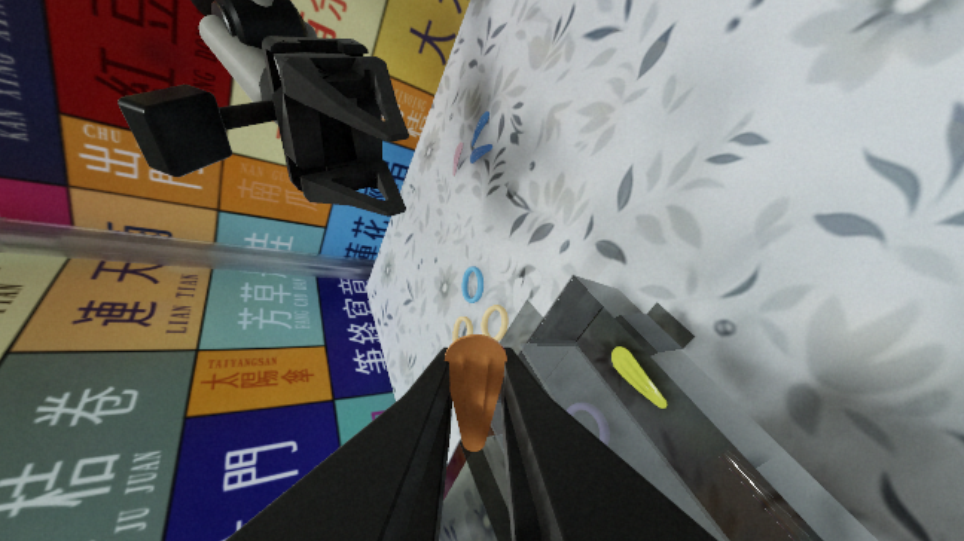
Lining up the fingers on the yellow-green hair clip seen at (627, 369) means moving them 10 centimetres right and 8 centimetres down.
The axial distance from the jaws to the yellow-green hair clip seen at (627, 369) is 9 centimetres.
